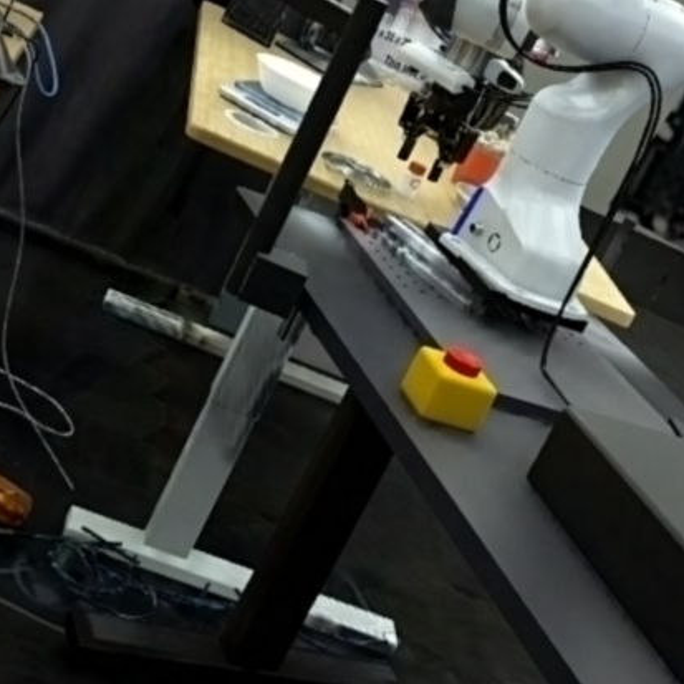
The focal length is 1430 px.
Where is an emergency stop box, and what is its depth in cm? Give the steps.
Pixel: (457, 401)
Endpoints: (410, 367), (488, 408)
Apparent span = √((488 - 410)² + (408 - 367)²) = 88 px
Actual span ≈ 9.1 cm
Depth = focal length × actual span / apparent span = 1430 × 9.1 / 88 = 147.9 cm
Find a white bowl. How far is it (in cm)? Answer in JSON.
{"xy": [284, 83], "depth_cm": 228.9}
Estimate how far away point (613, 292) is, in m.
2.318
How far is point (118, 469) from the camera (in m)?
2.642
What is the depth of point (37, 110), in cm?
336.8
